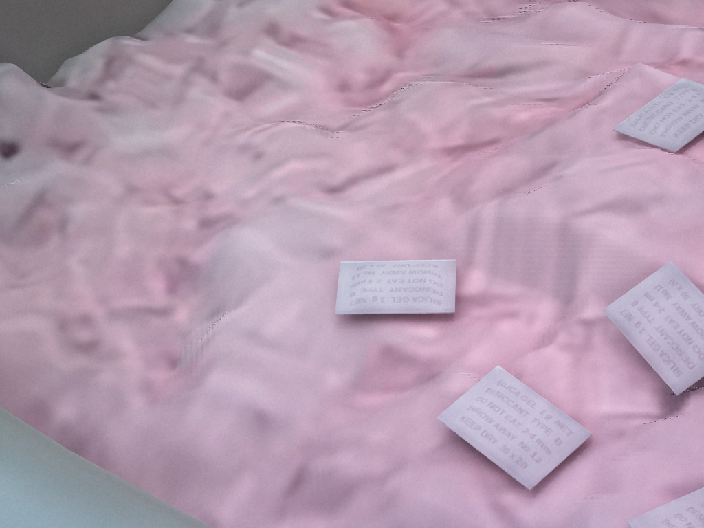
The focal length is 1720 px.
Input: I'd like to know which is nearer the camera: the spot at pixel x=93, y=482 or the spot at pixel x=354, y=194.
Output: In the depth comparison of the spot at pixel x=93, y=482 and the spot at pixel x=354, y=194, the closer one is the spot at pixel x=93, y=482.
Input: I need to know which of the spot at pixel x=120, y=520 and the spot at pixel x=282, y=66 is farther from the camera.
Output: Comparing how far the spot at pixel x=120, y=520 and the spot at pixel x=282, y=66 are from the camera, the farther is the spot at pixel x=282, y=66.
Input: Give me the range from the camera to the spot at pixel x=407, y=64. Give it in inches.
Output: From where the picture was taken, the spot at pixel x=407, y=64 is about 21.3 inches away.
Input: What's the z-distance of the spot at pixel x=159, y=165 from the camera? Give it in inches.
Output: Measured from the camera, the spot at pixel x=159, y=165 is 19.5 inches away.
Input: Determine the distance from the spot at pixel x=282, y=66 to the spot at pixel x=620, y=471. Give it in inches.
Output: Measured point to point, the spot at pixel x=282, y=66 and the spot at pixel x=620, y=471 are 8.1 inches apart.
